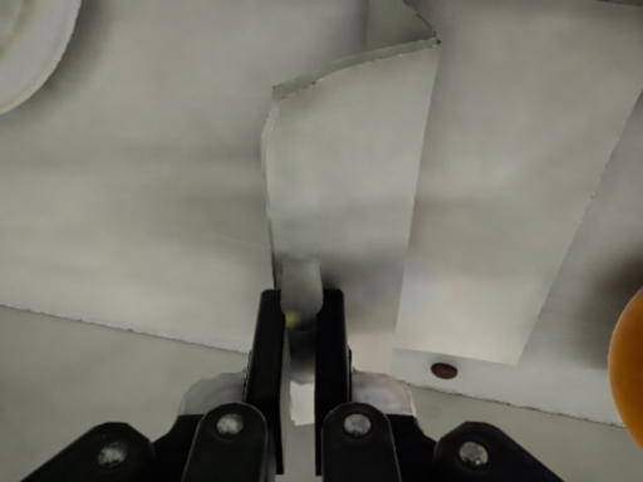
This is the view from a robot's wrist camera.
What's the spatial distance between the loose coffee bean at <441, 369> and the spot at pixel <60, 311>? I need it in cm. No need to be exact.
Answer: 17
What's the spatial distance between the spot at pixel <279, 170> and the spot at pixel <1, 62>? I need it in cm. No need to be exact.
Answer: 8
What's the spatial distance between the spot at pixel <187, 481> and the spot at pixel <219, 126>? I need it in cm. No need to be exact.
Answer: 10
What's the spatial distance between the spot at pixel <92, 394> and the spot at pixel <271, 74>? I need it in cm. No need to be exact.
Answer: 16
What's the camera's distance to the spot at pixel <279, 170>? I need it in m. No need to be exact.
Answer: 0.10
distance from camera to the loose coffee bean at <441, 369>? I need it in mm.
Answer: 207
